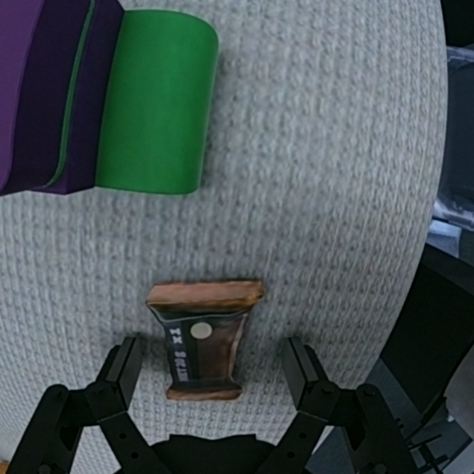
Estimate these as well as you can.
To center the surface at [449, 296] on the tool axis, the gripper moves 24.1 cm right and 1.2 cm down.
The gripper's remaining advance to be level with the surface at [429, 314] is 6.3 cm.
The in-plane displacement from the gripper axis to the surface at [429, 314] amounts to 23.7 cm right and 4.2 cm down.
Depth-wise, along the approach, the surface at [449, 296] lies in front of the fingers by 4.7 cm.
